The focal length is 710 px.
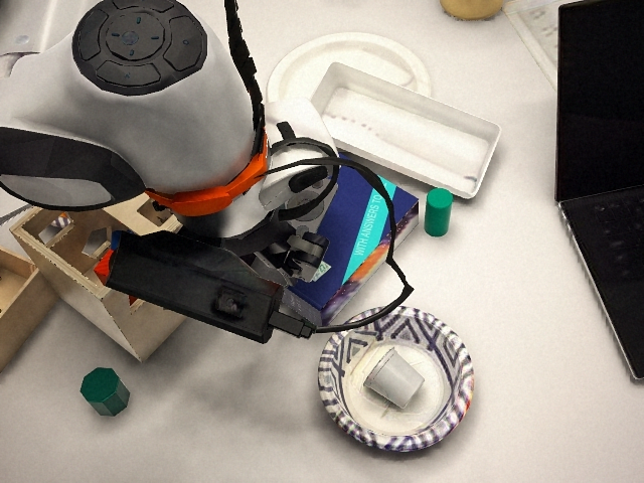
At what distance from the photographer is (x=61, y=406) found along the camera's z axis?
29.57 inches

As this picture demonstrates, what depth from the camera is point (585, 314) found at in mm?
768

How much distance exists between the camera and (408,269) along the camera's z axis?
0.815 metres

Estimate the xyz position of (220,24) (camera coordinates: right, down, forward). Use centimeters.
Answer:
(-15.2, -32.7, 107.4)

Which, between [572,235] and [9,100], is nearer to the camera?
[9,100]

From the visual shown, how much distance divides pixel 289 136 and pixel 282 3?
65.0 centimetres

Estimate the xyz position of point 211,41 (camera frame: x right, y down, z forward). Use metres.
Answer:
(-0.061, -0.110, 0.394)

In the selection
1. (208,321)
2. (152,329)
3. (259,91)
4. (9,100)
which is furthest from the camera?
(152,329)

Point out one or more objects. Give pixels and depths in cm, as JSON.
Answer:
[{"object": "green block", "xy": [95, 386], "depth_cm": 71.8}, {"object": "white plastic tray", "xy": [426, 155], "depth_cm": 88.8}, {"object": "green cylinder", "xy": [439, 224], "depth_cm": 81.4}, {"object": "coffee pod", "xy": [401, 378], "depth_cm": 69.7}]

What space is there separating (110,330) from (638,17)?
649 mm

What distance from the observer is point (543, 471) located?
0.680 meters

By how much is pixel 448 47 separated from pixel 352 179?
0.306m

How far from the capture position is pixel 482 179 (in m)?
0.841

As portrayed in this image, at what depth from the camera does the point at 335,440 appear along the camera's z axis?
0.711m

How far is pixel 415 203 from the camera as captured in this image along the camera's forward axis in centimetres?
81.3

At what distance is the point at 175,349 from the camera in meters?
0.778

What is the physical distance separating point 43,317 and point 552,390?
56.1 centimetres

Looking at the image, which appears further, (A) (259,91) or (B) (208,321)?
(B) (208,321)
